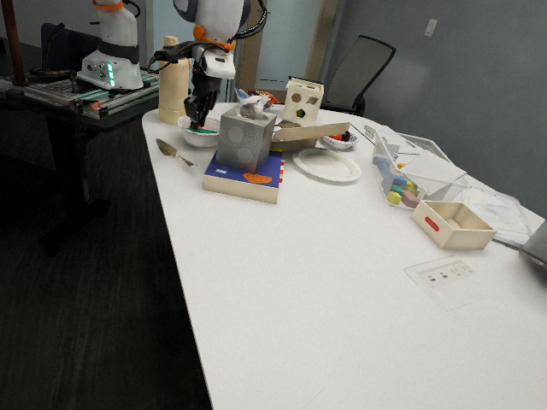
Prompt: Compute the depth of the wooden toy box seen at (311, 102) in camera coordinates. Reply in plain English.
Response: From the lens, the wooden toy box seen at (311, 102) is about 1.414 m away.

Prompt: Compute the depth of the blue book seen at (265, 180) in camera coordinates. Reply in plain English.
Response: From the lens, the blue book seen at (265, 180) is about 0.802 m away.

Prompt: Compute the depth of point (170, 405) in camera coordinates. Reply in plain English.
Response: From the lens, point (170, 405) is about 1.093 m away.

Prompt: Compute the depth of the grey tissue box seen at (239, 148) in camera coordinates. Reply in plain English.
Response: From the lens, the grey tissue box seen at (239, 148) is about 0.790 m away.

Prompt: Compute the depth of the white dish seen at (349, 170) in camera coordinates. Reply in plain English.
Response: From the lens, the white dish seen at (349, 170) is about 1.050 m away.

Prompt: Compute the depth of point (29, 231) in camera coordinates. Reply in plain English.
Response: From the lens, point (29, 231) is about 1.609 m away.

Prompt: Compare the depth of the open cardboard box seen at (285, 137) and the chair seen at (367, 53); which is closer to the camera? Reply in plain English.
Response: Comparing the open cardboard box seen at (285, 137) and the chair seen at (367, 53), the smaller distance from the camera belongs to the open cardboard box.

